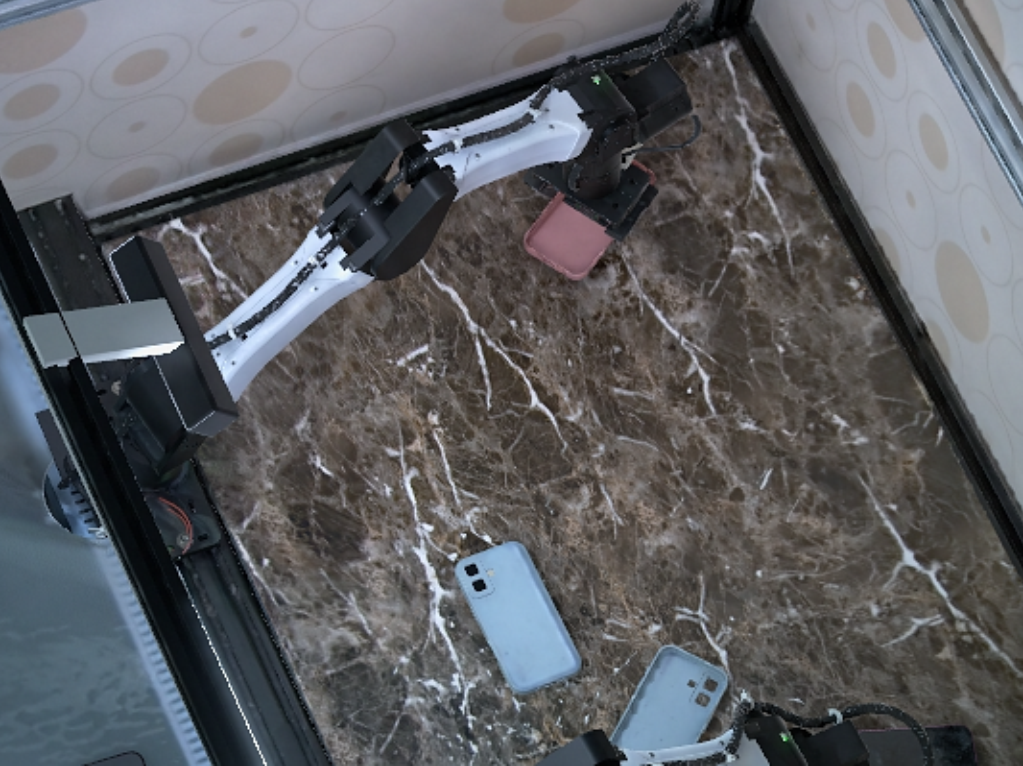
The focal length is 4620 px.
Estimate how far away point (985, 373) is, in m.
4.558
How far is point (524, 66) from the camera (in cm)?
477.6
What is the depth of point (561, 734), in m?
4.383
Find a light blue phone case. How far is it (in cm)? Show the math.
Location: (544, 638)
Opposite edges: (484, 551), (551, 685)
Apparent span = √((551 − 484)² + (685 − 551)²) = 150 px
Actual span ≈ 15.1 cm
Distance from the camera = focal length × actual span / apparent span = 4620 × 15.1 / 150 = 465.1 cm
